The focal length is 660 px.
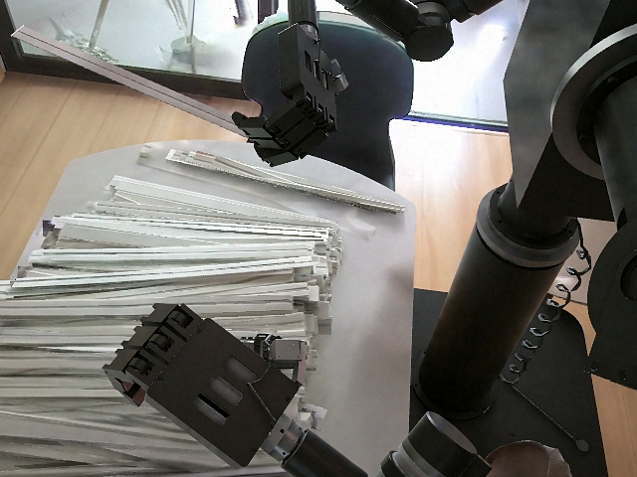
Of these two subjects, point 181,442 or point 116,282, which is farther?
point 116,282

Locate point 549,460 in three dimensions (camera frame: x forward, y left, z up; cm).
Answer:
(104.1, -36.5, -35.1)

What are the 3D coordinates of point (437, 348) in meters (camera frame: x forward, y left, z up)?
(1.421, -0.256, -0.237)

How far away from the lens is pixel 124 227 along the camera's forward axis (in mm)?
1285

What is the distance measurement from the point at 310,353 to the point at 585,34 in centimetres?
64.5

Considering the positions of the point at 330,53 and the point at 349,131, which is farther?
the point at 349,131

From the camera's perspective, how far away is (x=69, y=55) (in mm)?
1159

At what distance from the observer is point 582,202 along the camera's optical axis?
883 millimetres

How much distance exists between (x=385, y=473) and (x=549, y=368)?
1061mm

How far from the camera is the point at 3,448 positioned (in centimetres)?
100.8

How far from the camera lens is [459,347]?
1.341 m

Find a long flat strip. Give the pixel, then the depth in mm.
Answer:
(167,97), 1149 mm

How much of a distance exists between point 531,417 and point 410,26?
3.071 ft

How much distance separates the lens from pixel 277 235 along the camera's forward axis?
4.291ft

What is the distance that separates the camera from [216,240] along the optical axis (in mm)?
1268

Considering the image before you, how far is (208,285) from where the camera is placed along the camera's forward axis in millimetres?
1153

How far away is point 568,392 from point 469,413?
267 millimetres

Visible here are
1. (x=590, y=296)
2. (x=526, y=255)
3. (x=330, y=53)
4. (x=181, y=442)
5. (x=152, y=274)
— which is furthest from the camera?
(x=330, y=53)
